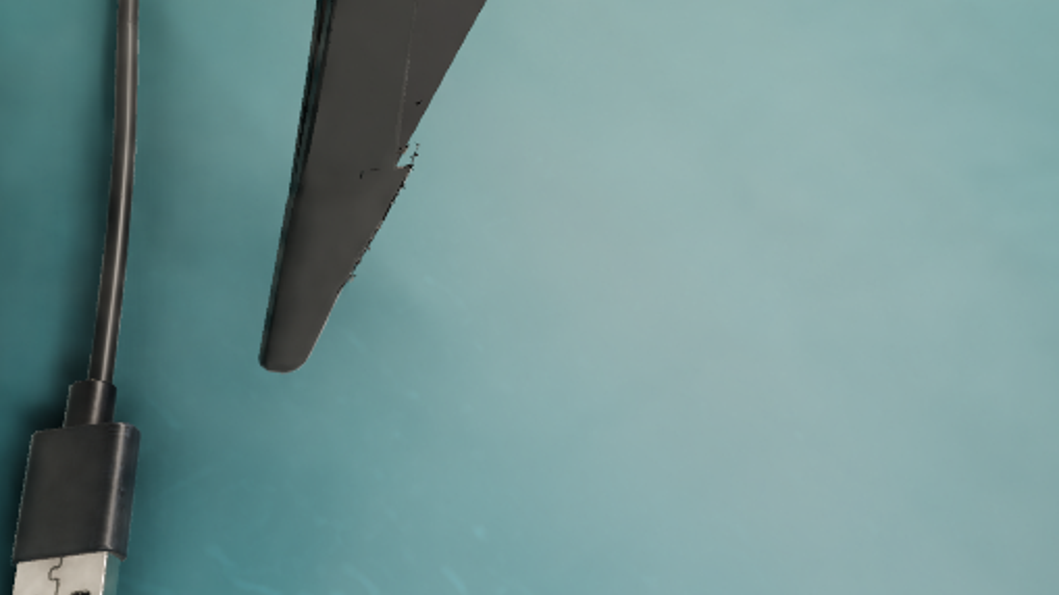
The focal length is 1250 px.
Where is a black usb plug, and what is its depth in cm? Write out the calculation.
Pixel: (96, 496)
Edges: (19, 516), (128, 534)
Apparent size = sqrt((128 - 19)^2 + (534 - 516)^2) = 110 px
Physical size: about 1.4 cm
Distance from the camera = focal length * physical size / apparent size = 1250 * 1.4 / 110 = 15.9 cm
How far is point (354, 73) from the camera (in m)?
0.14
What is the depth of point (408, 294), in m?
0.21
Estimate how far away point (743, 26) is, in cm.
27.8
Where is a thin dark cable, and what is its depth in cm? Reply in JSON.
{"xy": [121, 182], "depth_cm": 19.9}
